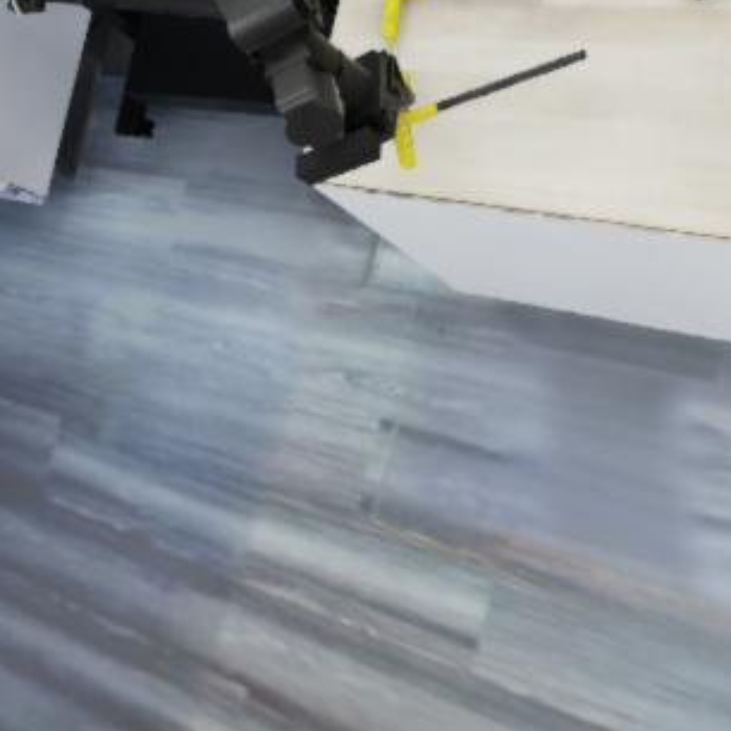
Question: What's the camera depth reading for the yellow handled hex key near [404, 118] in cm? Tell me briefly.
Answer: Looks like 97.9 cm.

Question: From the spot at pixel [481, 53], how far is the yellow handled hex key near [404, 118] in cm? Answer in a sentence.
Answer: The distance is about 13.7 cm.

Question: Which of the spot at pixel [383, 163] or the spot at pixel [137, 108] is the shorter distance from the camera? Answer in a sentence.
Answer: The spot at pixel [383, 163] is nearer.

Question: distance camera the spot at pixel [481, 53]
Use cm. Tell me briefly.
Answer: Maybe 103.1 cm.

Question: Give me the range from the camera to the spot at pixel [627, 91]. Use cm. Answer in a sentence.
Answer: I'd estimate 97.2 cm.

